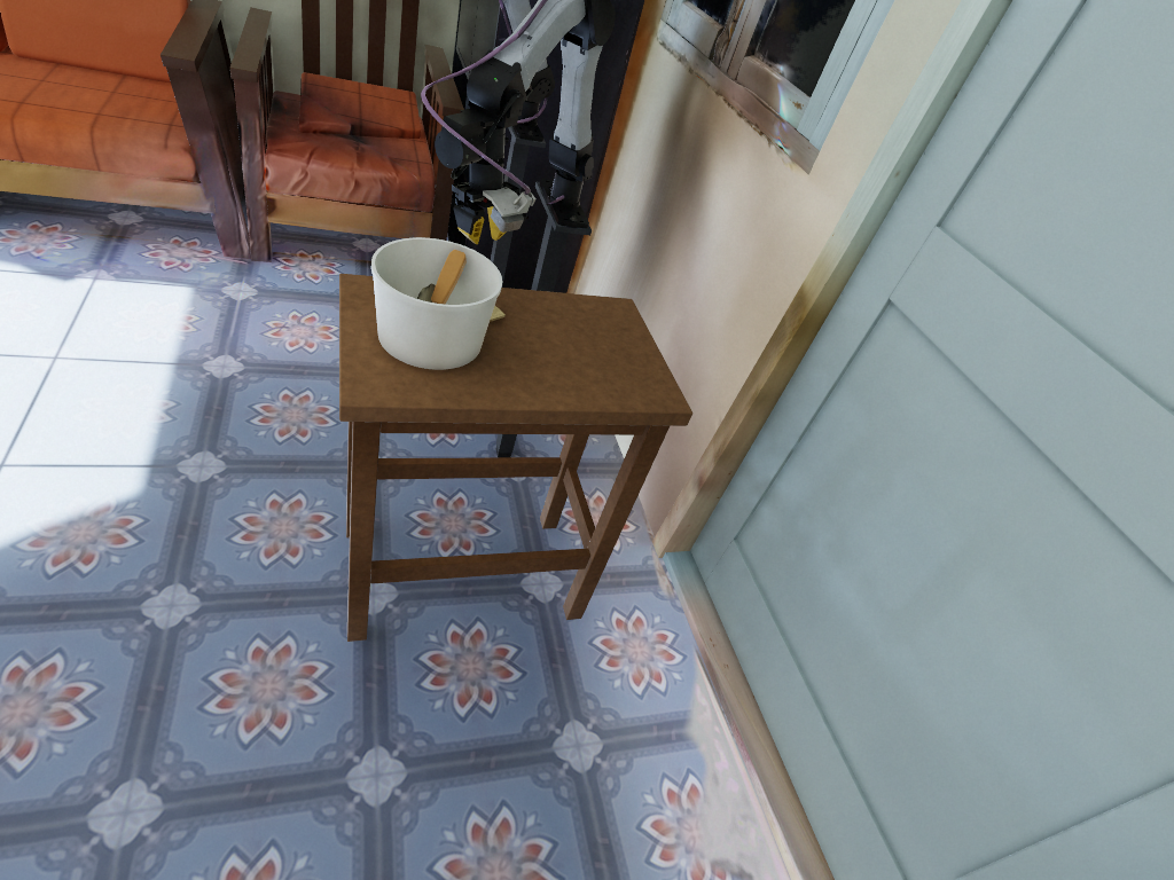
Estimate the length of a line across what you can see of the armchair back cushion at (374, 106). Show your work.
True size ~ 43.7 cm
Edges: (299, 102), (418, 109)
Size in the image = sqrt((418 - 299)**2 + (109 - 102)**2) = 119 px
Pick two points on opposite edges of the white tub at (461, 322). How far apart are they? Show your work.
True size ~ 18.2 cm
Edges: (375, 303), (494, 303)
Size in the image = 494 - 375 = 119 px
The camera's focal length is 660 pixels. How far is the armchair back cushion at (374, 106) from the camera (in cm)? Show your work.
Distance from the camera = focal length * true size / size in the image = 660 * 43.7 / 119 = 242.4 cm
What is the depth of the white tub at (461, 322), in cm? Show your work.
Distance from the camera = focal length * true size / size in the image = 660 * 18.2 / 119 = 100.9 cm
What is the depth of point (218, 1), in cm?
231.9
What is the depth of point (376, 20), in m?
2.458
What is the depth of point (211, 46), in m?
2.205
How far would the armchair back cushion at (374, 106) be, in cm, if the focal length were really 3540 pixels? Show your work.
Distance from the camera = focal length * true size / size in the image = 3540 * 43.7 / 119 = 1300.0 cm
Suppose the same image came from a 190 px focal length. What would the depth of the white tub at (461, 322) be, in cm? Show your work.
Distance from the camera = focal length * true size / size in the image = 190 * 18.2 / 119 = 29.1 cm
